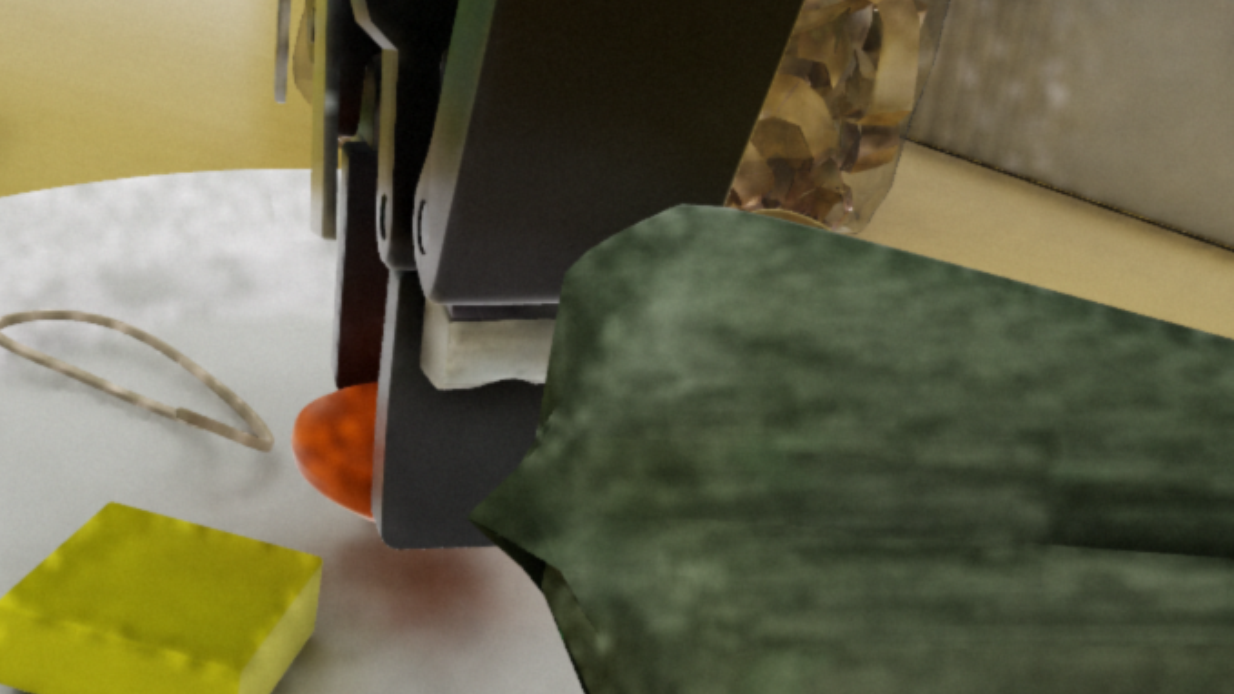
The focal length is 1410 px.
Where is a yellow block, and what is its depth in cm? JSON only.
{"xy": [195, 631], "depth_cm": 16.4}
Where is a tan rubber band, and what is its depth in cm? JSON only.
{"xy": [24, 351], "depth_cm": 24.5}
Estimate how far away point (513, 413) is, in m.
0.173
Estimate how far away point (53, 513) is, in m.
0.208
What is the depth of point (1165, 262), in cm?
39.2
